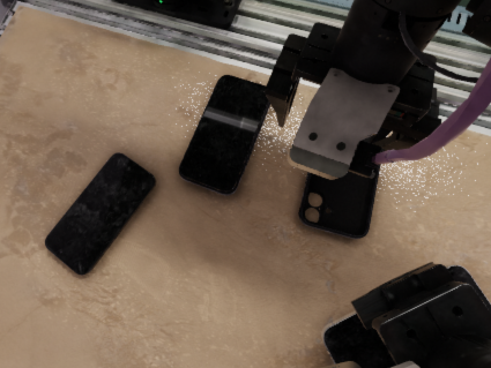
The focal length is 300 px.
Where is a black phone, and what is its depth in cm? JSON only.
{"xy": [95, 210], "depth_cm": 37.3}
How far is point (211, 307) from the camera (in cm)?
34.0
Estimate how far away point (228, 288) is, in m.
0.343
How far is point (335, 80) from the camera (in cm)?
22.1
